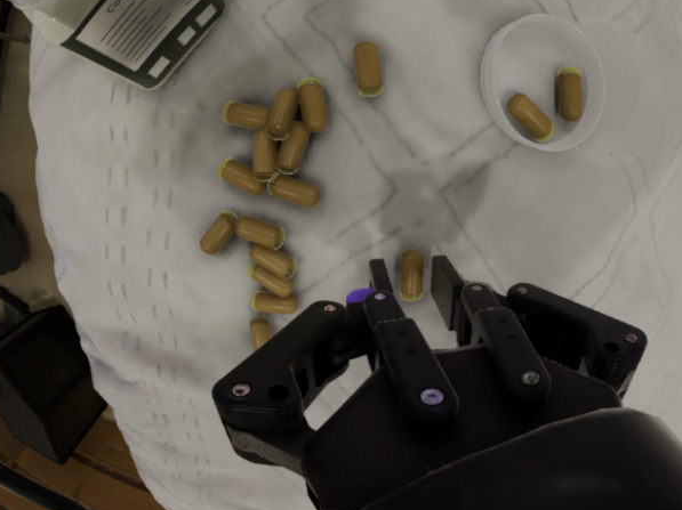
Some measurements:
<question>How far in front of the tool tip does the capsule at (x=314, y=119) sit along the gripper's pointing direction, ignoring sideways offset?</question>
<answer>1.3 centimeters.</answer>
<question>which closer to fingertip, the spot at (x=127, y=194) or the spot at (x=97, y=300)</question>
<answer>The spot at (x=127, y=194).</answer>
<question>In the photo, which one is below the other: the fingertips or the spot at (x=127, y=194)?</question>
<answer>The fingertips.</answer>
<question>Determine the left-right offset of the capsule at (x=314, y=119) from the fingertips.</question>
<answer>Left by 4.6 centimeters.</answer>
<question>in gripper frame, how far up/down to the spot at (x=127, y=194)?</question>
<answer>Up by 3.9 centimeters.</answer>
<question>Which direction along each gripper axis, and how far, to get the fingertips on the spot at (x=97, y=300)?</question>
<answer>Left by 20.0 centimeters / down by 3.3 centimeters / forward by 1.5 centimeters.</answer>
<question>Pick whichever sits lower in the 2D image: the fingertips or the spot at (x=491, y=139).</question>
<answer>The fingertips.</answer>
